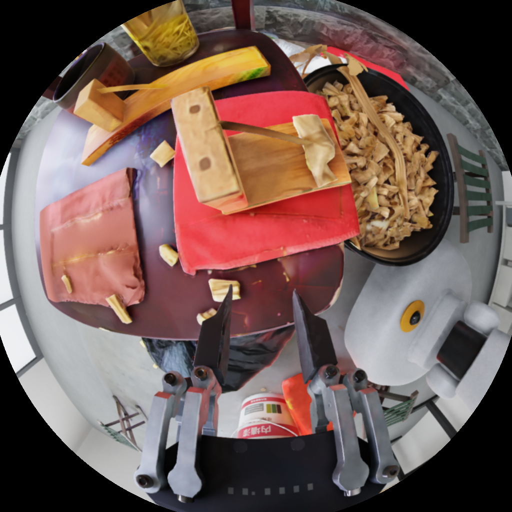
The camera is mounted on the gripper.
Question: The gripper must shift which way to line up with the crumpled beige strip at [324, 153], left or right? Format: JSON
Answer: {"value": "right"}

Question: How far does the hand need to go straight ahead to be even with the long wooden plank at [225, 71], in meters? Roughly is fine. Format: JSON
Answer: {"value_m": 0.09}

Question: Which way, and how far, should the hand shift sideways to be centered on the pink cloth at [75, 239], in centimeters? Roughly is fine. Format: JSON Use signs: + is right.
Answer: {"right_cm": -23}

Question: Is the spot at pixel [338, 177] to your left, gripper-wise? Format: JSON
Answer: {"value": false}

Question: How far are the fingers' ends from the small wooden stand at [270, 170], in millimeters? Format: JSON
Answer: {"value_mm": 86}

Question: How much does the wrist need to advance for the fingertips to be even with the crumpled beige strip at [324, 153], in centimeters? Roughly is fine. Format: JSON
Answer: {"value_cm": 3}

